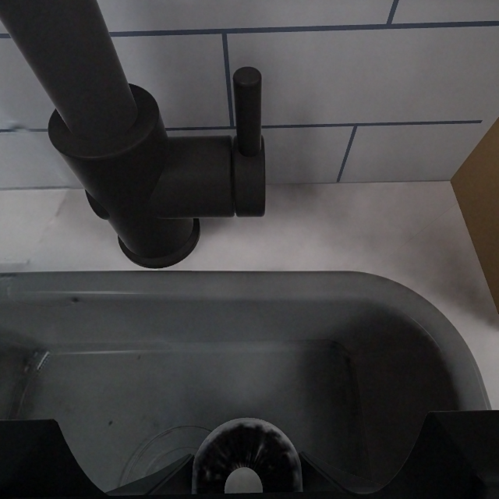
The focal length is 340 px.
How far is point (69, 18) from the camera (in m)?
0.068
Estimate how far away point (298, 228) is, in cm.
15.6
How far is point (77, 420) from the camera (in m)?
0.178
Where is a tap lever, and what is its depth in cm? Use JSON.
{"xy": [245, 88], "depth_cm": 8.6}
